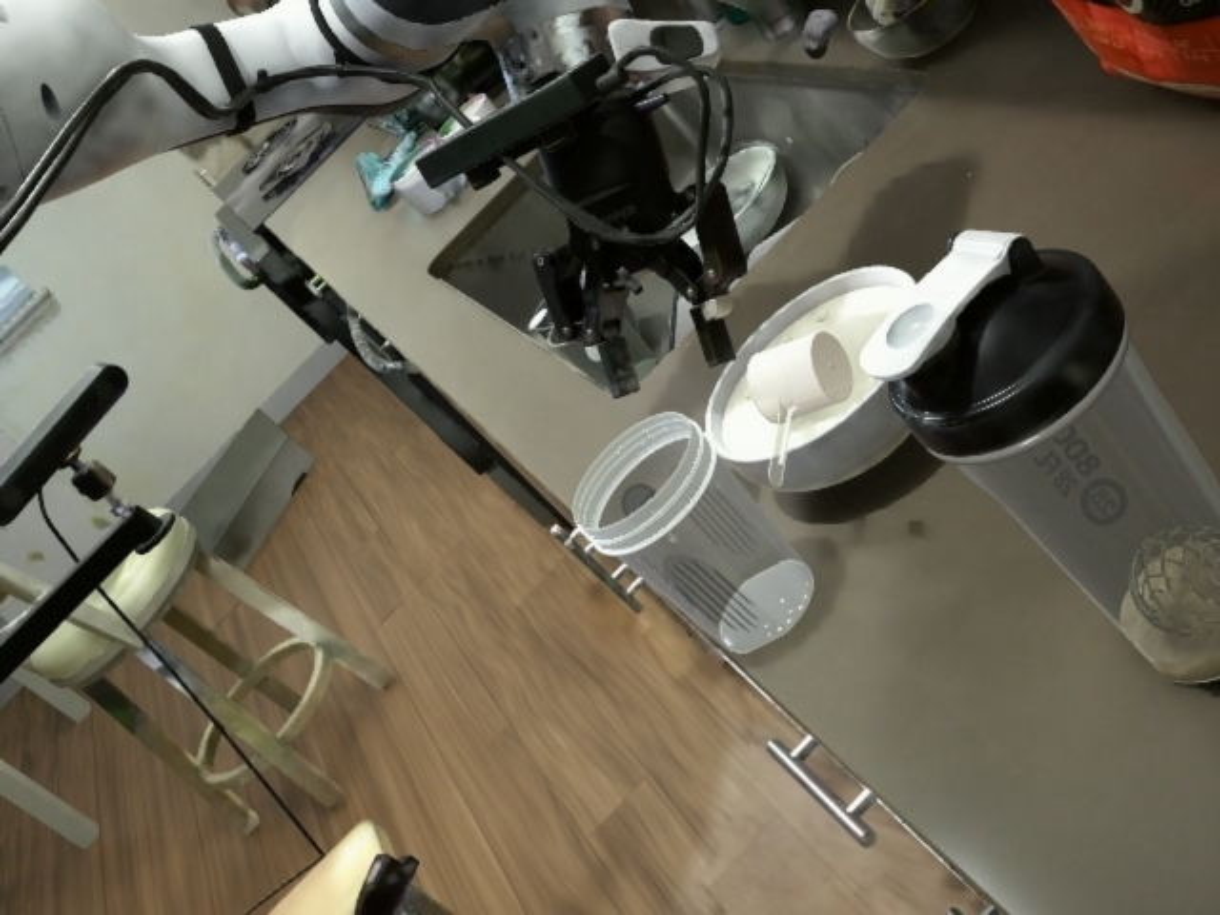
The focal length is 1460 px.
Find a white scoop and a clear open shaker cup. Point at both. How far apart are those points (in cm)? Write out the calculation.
White scoop: pixel (778, 387), depth ~ 87.5 cm
Clear open shaker cup: pixel (696, 561), depth ~ 82.8 cm
Offset across the image ~ 11.3 cm
Depth offset = 87.5 - 82.8 = 4.7 cm
Straight-line distance = sqrt(offset across the image**2 + depth offset**2) = sqrt(11.3**2 + 4.7**2) = 12.2 cm
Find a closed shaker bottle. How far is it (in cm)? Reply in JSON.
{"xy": [1161, 549], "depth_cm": 59.5}
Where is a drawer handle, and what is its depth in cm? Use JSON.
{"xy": [835, 801], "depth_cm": 91.9}
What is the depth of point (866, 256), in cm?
111.3
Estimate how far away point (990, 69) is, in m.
1.185
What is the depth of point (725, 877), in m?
2.153
